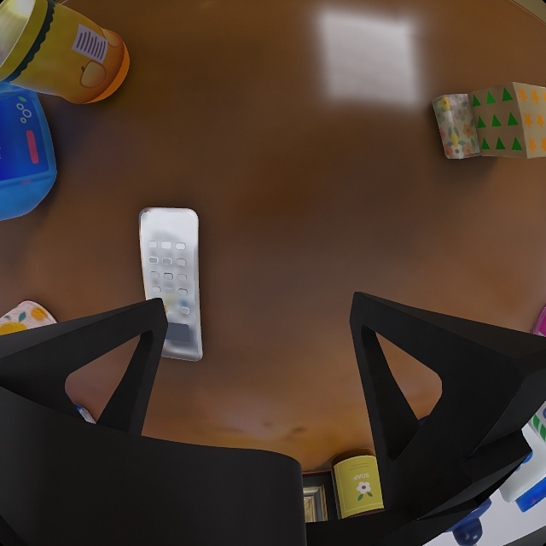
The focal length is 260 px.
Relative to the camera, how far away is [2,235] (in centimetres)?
20.2

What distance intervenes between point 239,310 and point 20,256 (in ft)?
0.91

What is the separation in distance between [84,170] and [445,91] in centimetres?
32.6

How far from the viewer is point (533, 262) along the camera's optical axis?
0.700ft

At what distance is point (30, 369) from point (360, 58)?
0.820 ft

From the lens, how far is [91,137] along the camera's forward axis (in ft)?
0.56

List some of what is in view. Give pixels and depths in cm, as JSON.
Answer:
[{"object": "small floral box", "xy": [456, 125], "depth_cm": 15.0}, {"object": "white remote control", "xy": [171, 233], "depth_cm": 18.9}]

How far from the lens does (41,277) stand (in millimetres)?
223

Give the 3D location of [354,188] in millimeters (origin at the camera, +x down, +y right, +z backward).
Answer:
(-66, 64, -193)

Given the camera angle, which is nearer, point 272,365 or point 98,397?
point 272,365

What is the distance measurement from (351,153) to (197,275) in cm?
15.3

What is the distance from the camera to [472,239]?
0.675 ft

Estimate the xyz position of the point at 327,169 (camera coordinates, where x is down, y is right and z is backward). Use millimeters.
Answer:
(-79, 41, -188)

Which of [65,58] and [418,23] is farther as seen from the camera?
[418,23]

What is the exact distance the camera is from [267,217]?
202mm

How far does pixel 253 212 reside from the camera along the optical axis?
20.1 centimetres

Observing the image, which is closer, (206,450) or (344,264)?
(206,450)

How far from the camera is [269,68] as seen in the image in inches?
6.20
